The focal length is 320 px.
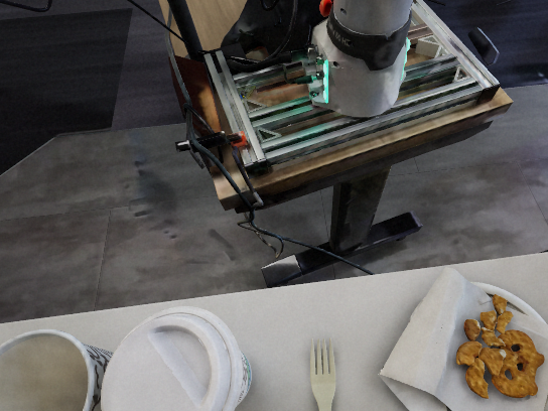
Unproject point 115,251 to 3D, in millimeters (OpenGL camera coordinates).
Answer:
(-638, -197, -1389)

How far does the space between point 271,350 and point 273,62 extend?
499mm

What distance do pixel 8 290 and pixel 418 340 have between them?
5.267 ft

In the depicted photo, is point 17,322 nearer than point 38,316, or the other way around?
point 17,322

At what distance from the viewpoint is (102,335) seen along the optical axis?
0.35 m

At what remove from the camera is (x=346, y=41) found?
0.47 metres

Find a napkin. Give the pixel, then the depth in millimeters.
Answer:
(409, 365), 257 millimeters

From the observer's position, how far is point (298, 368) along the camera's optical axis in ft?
0.99

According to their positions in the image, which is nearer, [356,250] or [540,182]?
[356,250]

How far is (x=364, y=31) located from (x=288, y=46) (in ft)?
1.01

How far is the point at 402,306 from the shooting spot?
1.043 ft

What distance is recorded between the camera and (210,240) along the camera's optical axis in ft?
4.46

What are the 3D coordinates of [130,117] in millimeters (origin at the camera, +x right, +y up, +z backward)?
(-714, 440, -1772)

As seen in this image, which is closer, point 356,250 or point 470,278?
point 470,278

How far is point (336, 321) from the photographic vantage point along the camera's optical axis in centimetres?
32.0

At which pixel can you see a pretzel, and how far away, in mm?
[474, 382], 256 mm

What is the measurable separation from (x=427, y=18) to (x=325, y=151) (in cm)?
40.5

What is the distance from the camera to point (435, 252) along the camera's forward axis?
1.20m

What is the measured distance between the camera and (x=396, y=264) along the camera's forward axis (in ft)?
3.94

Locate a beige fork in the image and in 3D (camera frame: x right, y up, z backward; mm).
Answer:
(319,383), at (46, -173, -292)
